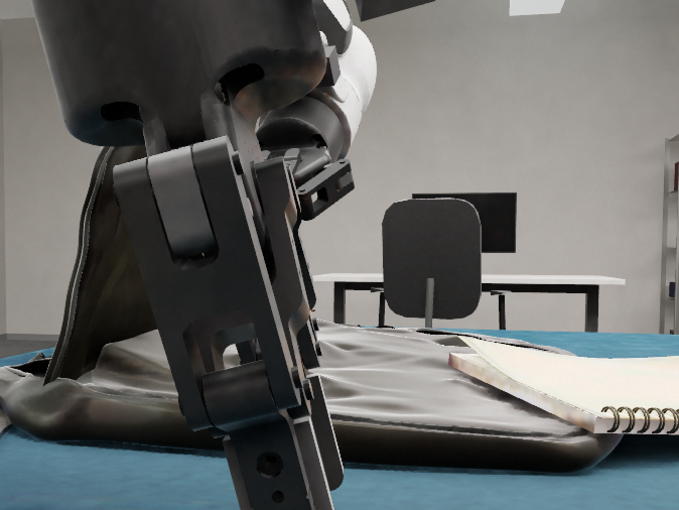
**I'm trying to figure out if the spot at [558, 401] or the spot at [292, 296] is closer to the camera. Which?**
the spot at [292, 296]

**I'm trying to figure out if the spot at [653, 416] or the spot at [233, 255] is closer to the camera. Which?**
the spot at [233, 255]

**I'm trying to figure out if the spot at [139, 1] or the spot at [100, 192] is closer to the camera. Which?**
the spot at [139, 1]

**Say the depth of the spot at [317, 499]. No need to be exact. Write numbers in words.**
twenty centimetres

